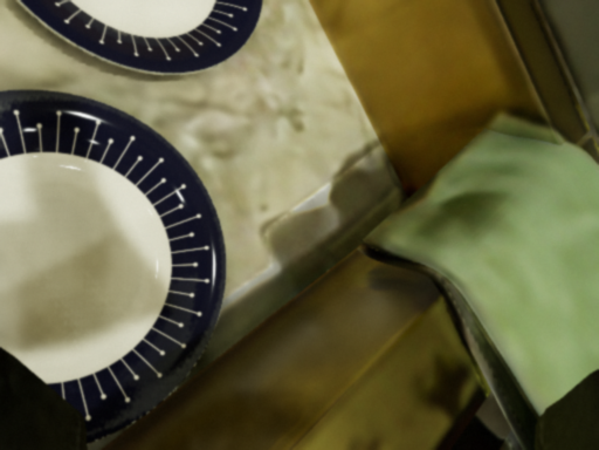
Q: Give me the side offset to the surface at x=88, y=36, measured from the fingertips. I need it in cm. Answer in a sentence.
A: Measured left/right from the fingertips, the surface at x=88, y=36 sits 10.1 cm left.
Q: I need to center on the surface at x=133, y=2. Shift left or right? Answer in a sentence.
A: From the hand's current position, the surface at x=133, y=2 is to the left.
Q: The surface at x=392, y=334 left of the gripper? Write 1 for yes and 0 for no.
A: 0
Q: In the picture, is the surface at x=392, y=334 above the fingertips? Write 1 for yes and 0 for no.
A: 1.
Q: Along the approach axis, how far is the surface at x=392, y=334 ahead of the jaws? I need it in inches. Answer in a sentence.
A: The axial distance from the jaws to the surface at x=392, y=334 is 3.3 in.
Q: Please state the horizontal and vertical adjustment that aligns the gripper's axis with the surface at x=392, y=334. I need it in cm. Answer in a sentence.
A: In gripper coordinates, pointing the fingers straight at the surface at x=392, y=334 calls for a shift of 3.3 cm right and 1.7 cm down.
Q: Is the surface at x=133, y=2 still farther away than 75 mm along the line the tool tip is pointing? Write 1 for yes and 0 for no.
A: 1
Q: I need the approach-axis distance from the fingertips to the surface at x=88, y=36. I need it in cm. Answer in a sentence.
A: The along-axis distance from the fingertips to the surface at x=88, y=36 works out to 15.2 cm.
